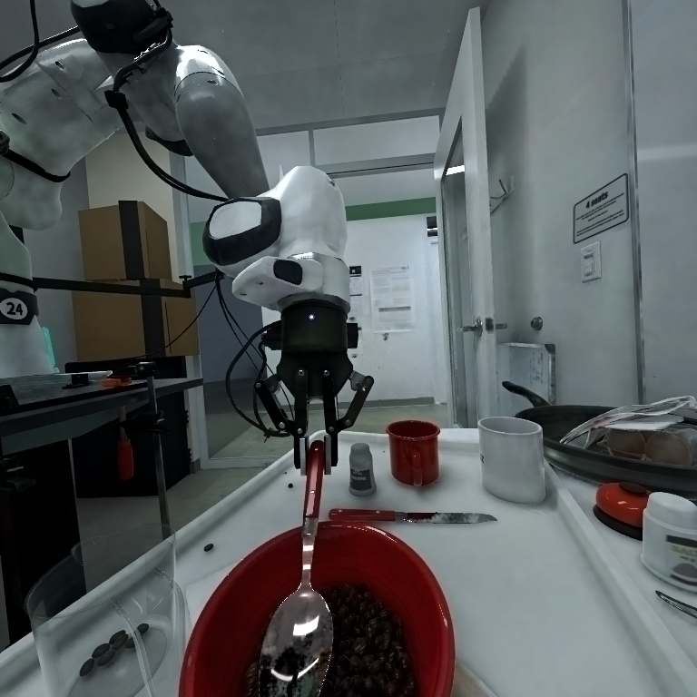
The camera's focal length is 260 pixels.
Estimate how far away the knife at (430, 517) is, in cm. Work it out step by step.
Actual size ≈ 21.2 cm
Opposite edges: (328, 514), (497, 519)
Apparent size = sqrt((497 - 328)^2 + (519 - 514)^2) = 169 px
Depth = focal length * actual size / apparent size = 260 * 21.2 / 169 = 32.6 cm
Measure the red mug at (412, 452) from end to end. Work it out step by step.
Actual size ≈ 11.2 cm
Opposite edges: (412, 420), (412, 485)
Apparent size = 485 - 420 = 65 px
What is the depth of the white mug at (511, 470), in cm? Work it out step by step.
Actual size ≈ 12.2 cm
Opposite edges: (509, 417), (513, 502)
Apparent size = sqrt((513 - 509)^2 + (502 - 417)^2) = 85 px
Depth = focal length * actual size / apparent size = 260 * 12.2 / 85 = 37.3 cm
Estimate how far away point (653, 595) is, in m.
0.232
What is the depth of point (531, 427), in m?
0.395
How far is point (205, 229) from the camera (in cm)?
30.8
